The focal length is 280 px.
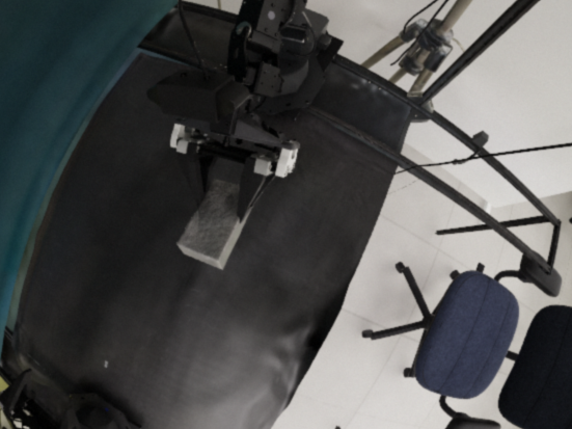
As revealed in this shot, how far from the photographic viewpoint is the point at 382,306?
1.261 m

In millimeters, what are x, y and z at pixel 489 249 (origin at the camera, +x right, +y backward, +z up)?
(1246, -1354, -210)

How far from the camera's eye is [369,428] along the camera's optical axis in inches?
45.89

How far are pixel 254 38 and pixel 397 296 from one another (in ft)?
4.358

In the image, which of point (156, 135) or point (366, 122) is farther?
point (366, 122)

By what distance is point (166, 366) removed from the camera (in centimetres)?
47.7

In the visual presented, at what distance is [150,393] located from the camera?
18.23 inches

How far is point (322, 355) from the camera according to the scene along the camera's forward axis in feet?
3.961

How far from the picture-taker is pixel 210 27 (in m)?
0.586

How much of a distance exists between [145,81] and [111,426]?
0.806m

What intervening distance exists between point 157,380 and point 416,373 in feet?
2.738

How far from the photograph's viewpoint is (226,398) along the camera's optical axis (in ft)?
1.564

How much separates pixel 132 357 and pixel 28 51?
2.142ft

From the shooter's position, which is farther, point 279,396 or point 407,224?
point 407,224

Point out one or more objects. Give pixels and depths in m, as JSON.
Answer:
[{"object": "white sponge", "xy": [213, 222], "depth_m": 0.321}]

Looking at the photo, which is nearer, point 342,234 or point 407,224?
point 342,234

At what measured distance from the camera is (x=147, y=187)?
0.518 meters

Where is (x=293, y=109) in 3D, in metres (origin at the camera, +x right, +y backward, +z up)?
(0.014, -0.539, 0.216)
